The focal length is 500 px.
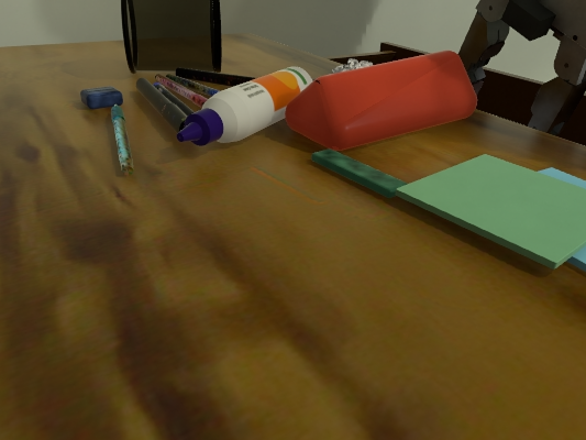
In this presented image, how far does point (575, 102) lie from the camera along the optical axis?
515 mm

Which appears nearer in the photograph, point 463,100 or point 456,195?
point 456,195

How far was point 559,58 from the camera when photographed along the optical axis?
483 mm

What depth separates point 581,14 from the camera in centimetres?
44.4

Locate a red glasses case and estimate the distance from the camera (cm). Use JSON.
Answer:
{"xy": [408, 83], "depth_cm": 38.4}

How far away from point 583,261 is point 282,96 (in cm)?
24.0

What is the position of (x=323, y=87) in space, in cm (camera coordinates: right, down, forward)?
(2.2, -9.4, 35.3)

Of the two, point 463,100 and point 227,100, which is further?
point 463,100

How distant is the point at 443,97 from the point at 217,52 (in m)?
0.24

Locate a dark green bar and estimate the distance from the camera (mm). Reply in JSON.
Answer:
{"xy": [387, 182], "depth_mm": 299}

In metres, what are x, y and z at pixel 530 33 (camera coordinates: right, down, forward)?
(0.229, -0.180, 0.471)

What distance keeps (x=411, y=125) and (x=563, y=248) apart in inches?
6.93

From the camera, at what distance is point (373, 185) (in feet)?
0.98

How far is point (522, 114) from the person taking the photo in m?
0.68

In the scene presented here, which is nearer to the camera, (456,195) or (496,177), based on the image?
(456,195)

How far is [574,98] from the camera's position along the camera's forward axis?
505 millimetres

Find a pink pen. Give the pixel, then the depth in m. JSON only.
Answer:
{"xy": [179, 88], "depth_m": 0.463}

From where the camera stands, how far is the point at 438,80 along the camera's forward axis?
401 millimetres

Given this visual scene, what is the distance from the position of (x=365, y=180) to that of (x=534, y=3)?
1.037 feet

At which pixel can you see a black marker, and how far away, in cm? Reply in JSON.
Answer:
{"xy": [152, 91], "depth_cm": 42.5}

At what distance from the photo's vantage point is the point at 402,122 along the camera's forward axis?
1.227 ft
